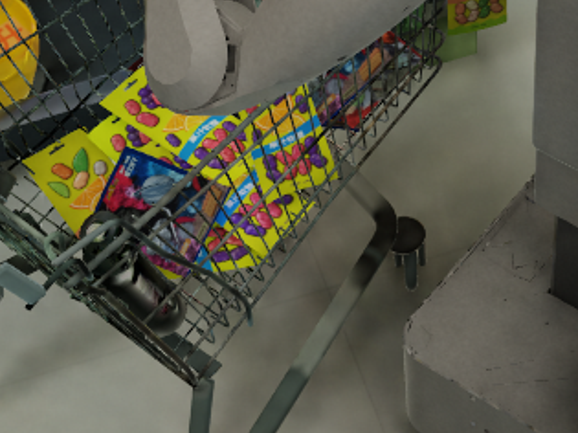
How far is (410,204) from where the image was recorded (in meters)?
2.951

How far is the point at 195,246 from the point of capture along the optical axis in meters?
2.351

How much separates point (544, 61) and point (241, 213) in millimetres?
454

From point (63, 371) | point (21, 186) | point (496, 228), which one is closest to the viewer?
point (496, 228)

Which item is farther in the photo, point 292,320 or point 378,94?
point 292,320

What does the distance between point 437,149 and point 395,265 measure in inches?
10.86

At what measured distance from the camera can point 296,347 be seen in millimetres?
2807

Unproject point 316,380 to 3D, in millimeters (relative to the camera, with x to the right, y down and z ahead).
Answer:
(40, 240, 2770)

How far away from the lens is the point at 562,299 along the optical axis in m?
2.527

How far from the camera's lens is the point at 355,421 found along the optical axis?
107.22 inches

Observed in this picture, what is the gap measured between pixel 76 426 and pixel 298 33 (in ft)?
3.716

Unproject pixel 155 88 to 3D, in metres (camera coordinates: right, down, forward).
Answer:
(-0.133, -0.127, 1.887)

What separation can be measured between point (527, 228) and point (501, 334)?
0.585 feet

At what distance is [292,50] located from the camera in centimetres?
179.0

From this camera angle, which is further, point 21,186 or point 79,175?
point 21,186

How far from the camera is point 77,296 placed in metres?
2.309

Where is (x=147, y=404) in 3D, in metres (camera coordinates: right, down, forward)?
(-0.206, 0.275, 2.768)

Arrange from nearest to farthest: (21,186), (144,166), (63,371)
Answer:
(144,166) < (63,371) < (21,186)

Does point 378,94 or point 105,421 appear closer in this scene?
point 378,94

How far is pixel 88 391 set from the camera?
2.790 metres

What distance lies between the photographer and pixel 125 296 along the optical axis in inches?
86.76

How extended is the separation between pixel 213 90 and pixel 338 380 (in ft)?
3.263

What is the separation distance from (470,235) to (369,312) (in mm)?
207
